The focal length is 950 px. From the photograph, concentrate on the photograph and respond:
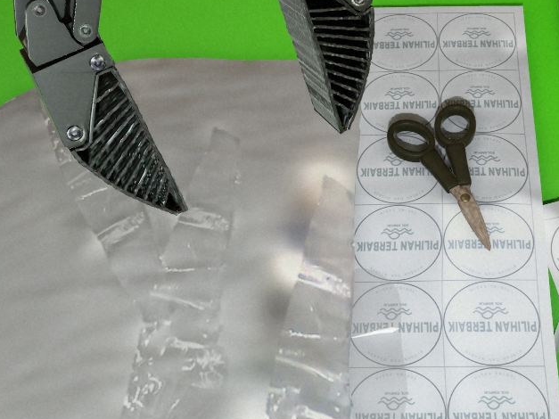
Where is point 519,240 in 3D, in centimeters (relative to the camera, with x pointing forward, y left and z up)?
(49.7, -12.7, -1.6)

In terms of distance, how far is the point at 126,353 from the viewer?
45.9cm

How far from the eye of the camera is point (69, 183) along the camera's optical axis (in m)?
0.533

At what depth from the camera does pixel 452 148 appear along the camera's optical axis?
0.527 m

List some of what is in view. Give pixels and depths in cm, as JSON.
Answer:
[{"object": "black handled scissors", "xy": [458, 189], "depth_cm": 51.5}]

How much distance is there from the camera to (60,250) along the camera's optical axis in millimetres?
506

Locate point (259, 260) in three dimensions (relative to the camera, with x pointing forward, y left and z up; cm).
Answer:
(48.9, 1.0, -2.6)

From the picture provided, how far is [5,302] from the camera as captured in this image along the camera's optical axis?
0.500 meters

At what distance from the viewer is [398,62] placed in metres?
0.576

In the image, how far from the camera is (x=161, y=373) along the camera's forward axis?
1.479 ft

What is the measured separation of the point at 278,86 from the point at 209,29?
75mm

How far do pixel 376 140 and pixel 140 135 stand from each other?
0.240 m

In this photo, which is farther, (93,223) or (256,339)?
(93,223)

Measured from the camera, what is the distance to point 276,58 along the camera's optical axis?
59.5 cm

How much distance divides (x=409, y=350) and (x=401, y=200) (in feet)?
0.296

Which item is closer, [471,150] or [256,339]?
[256,339]

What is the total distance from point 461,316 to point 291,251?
0.093 meters

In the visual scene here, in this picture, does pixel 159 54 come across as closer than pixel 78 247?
No
